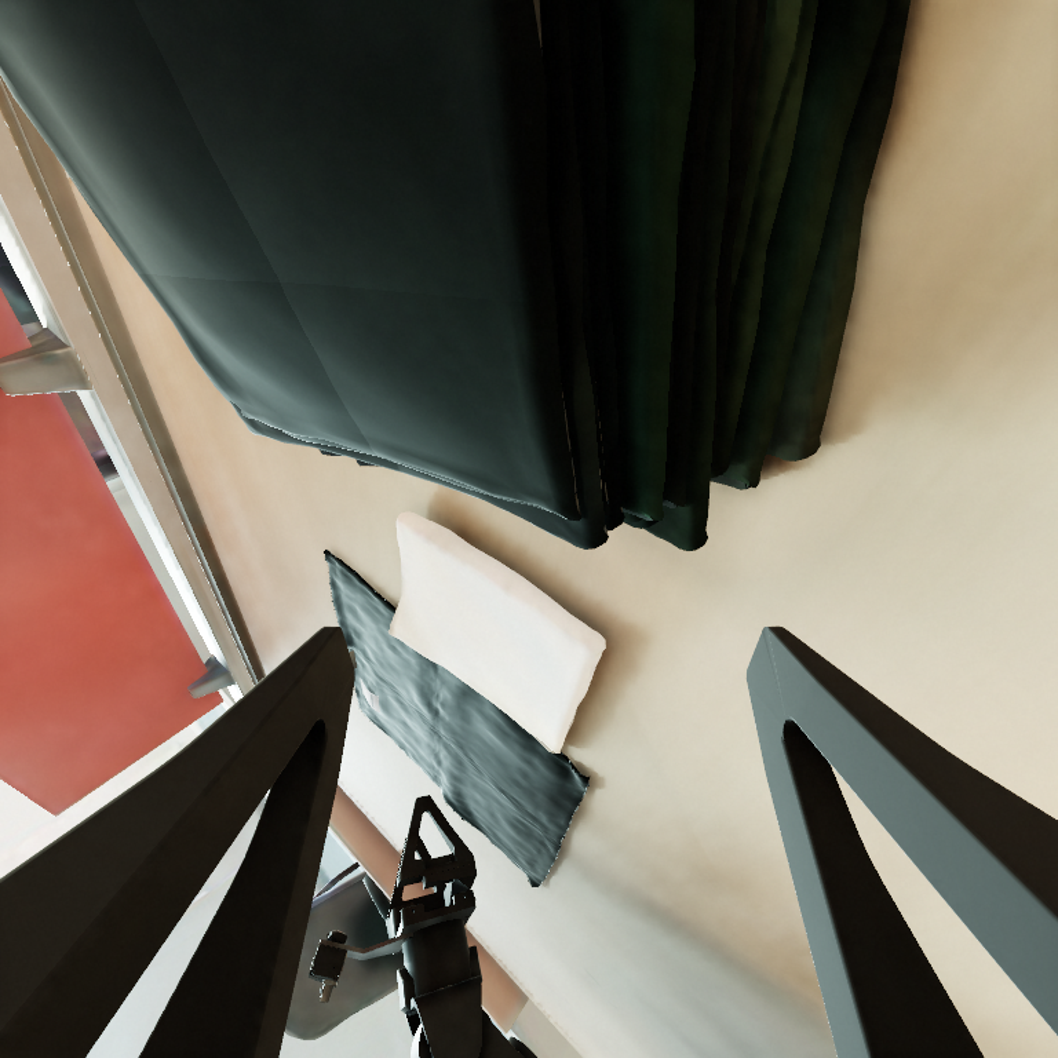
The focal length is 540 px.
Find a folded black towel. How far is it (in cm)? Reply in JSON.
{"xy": [830, 138], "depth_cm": 13.0}
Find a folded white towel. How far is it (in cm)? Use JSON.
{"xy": [557, 668], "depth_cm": 32.7}
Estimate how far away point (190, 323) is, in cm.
18.5
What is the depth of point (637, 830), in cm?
39.7
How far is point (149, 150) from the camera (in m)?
0.130
